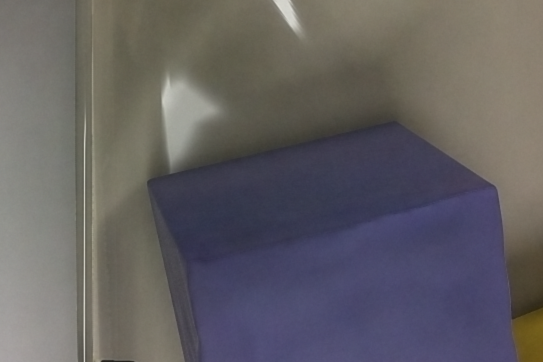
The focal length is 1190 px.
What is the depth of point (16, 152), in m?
0.306
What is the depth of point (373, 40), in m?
0.273
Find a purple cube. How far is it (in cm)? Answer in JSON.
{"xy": [291, 357], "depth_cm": 23.0}
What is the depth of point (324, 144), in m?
0.273
